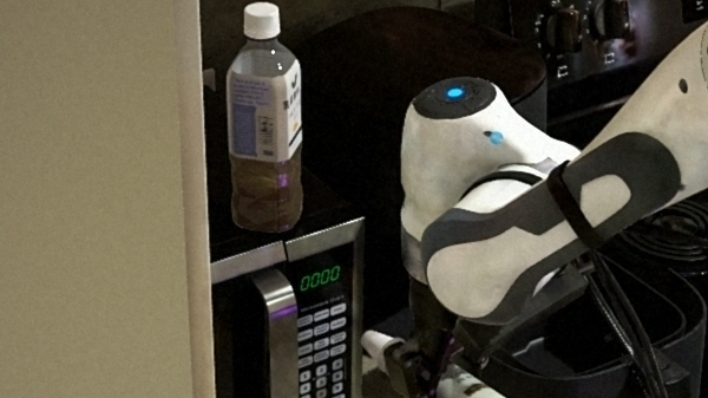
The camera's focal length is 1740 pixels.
<question>Who's farther from the camera here, the black stove knob seen at [552, 32] or the plastic bottle seen at [269, 129]?
[a] the plastic bottle
[b] the black stove knob</question>
<answer>[b] the black stove knob</answer>
<question>Grasp planning: width of the plastic bottle seen at [269, 129]?
[a] 0.2 feet
[b] 0.4 feet</question>
<answer>[a] 0.2 feet</answer>
